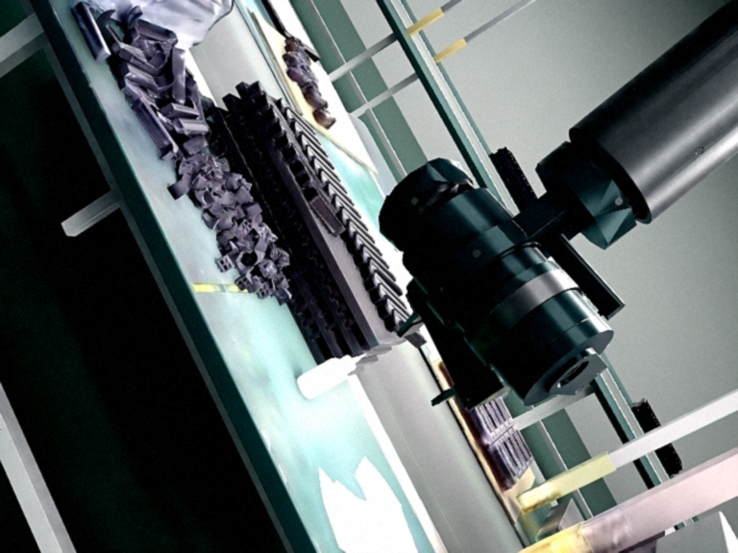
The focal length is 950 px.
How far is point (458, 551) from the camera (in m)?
1.678
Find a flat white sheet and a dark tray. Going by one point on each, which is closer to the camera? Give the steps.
Flat white sheet: pixel (354, 535), depth ≈ 129.1 cm
Dark tray: pixel (357, 293), depth ≈ 154.3 cm
Compare the depths: 129.1 < 154.3
Closer: flat white sheet
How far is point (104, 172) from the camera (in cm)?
259.8
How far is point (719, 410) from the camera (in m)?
2.067
